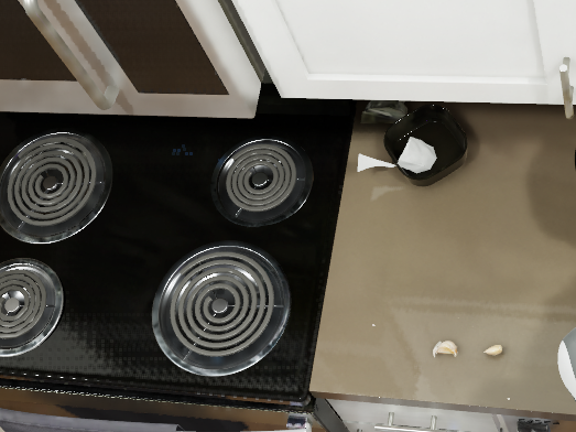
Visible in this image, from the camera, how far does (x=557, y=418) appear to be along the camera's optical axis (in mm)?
2217

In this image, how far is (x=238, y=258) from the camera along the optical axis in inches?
96.18

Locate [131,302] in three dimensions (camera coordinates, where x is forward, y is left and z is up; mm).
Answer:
(2470, 285, -157)

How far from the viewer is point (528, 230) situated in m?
2.34

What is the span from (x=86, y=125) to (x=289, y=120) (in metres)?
0.41

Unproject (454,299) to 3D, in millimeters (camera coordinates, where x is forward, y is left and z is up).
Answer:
(2317, -284, -142)

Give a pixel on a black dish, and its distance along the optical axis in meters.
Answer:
(446,140), 2.442 meters

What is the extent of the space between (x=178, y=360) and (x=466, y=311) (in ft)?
1.68

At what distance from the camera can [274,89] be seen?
252.0cm

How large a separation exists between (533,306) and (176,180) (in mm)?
717

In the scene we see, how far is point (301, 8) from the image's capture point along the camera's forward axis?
5.956 ft

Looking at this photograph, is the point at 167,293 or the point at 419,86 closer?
the point at 419,86

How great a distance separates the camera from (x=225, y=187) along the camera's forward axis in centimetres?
253.9

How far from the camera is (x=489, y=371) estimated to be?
2248 millimetres

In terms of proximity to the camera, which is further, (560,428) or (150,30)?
(560,428)

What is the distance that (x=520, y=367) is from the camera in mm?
2238

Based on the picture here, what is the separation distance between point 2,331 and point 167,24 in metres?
0.94

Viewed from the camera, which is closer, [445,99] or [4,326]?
[445,99]
